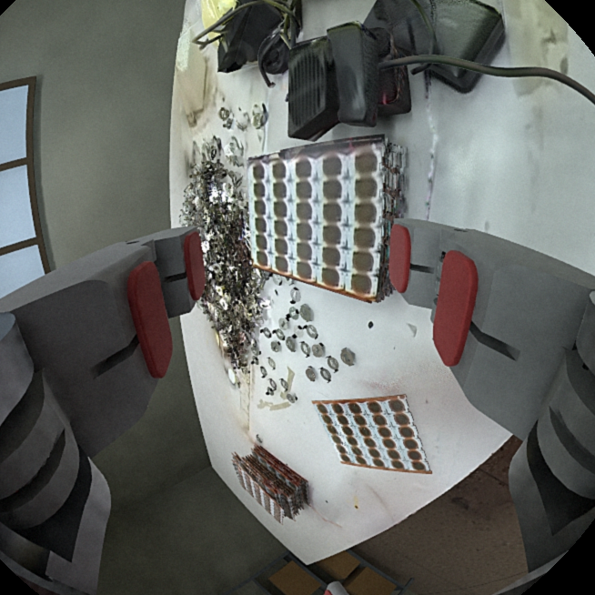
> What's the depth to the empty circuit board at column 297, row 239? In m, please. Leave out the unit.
0.24
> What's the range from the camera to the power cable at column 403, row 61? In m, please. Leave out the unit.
0.12
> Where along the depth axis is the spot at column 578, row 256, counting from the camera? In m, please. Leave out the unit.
0.11
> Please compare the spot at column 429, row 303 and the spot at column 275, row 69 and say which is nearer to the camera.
spot at column 429, row 303
